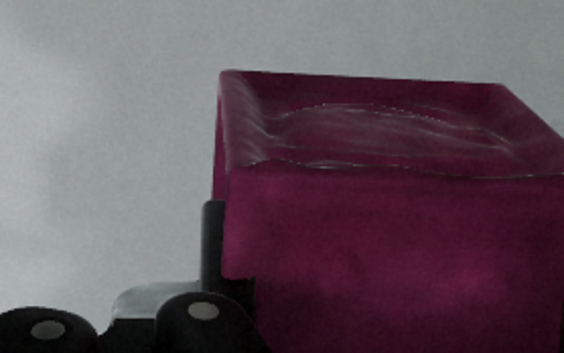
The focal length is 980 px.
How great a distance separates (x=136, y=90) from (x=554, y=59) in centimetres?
15.0

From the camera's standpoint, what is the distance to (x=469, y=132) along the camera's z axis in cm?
16.1

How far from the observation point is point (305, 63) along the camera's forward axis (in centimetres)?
35.1

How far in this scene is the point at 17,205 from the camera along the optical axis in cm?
36.1

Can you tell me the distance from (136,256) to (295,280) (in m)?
0.24

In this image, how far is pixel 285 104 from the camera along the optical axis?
171mm

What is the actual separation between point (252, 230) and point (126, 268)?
24.5 centimetres

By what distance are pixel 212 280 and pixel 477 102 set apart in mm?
70

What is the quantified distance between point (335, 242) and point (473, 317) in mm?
24

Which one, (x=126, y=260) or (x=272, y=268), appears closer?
(x=272, y=268)

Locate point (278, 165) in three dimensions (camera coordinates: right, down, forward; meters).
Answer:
(0.000, -0.002, 0.132)

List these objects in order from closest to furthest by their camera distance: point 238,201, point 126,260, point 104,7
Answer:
point 238,201 < point 104,7 < point 126,260

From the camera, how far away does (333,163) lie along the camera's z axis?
141mm

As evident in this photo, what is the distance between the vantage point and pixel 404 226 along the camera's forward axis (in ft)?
0.45

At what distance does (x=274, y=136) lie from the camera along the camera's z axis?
15.5 cm

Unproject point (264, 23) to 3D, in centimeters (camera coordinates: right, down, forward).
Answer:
(-0.6, -5.4, 34.5)

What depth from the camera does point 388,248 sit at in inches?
5.50

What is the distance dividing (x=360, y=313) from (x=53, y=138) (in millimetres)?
234

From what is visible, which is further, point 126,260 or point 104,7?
point 126,260

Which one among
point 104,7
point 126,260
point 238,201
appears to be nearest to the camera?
point 238,201

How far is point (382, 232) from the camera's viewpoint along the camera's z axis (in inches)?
5.47

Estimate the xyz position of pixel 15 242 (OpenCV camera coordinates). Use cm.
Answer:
(-10.0, 2.5, 36.5)
